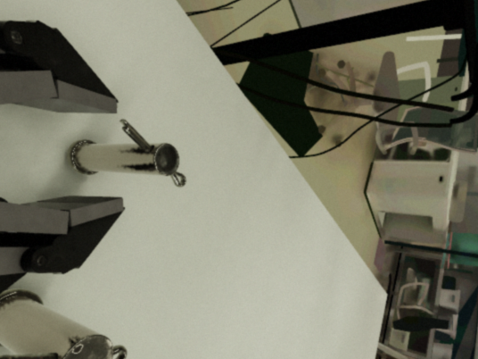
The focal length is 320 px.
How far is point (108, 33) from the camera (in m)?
0.173
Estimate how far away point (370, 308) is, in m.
0.767
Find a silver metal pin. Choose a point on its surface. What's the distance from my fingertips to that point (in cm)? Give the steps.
Where the fingertips would meet: pixel (92, 156), depth ~ 14.9 cm
Silver metal pin: pixel (86, 151), depth ~ 15.7 cm
Ahead = object depth - fingertip depth = 15.7 - 14.9 = 0.8 cm
Right of the fingertips ~ -0.8 cm
Down from the fingertips ~ -0.4 cm
Total distance = sqrt(ahead**2 + right**2 + down**2) = sqrt(0.8**2 + (-0.8)**2 + (-0.4)**2) = 1.2 cm
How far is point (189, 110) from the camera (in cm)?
22.7
